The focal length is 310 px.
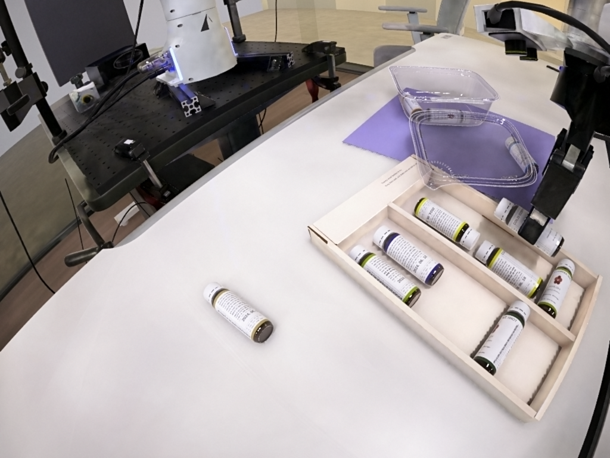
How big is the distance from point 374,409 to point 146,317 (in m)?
0.248

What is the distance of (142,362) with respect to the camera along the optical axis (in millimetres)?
262

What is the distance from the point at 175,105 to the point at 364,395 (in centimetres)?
58.7

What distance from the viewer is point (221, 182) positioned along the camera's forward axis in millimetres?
436

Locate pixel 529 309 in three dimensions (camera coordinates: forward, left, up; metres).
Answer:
(0.224, -0.206, -0.074)

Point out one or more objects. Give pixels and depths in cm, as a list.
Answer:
- clear container (479,150): 35.4 cm
- navy banded bottle (430,275): 26.6 cm
- chair (453,8): 131.7 cm

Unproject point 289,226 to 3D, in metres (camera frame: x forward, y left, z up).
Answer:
(0.360, 0.018, 0.002)

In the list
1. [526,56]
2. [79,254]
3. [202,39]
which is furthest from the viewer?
[202,39]

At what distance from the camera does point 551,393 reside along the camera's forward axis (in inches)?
6.56

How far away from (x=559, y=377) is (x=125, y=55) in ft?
4.438

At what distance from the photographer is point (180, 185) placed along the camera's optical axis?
87.9cm

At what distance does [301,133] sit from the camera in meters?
0.500

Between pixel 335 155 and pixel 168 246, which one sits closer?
pixel 168 246

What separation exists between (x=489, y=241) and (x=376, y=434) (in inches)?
9.31

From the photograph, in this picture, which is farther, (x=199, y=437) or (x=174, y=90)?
(x=174, y=90)

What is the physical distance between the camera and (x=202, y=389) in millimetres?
241

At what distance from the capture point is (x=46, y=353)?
0.886ft

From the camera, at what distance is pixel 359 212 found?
1.064ft
